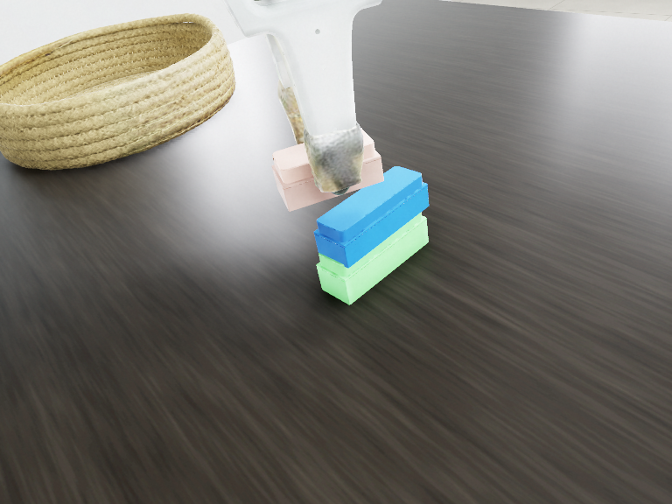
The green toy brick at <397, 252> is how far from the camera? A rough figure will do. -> Around 26 centimetres.
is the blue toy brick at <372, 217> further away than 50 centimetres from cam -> Nope.
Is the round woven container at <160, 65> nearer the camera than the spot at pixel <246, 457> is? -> Nope.
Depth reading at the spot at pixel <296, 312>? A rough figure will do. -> Around 25 centimetres.
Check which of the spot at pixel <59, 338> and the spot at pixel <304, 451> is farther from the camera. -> The spot at pixel <59, 338>.
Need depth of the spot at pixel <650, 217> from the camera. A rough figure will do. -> Around 26 centimetres.
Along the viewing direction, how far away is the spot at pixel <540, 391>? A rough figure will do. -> Around 20 centimetres.
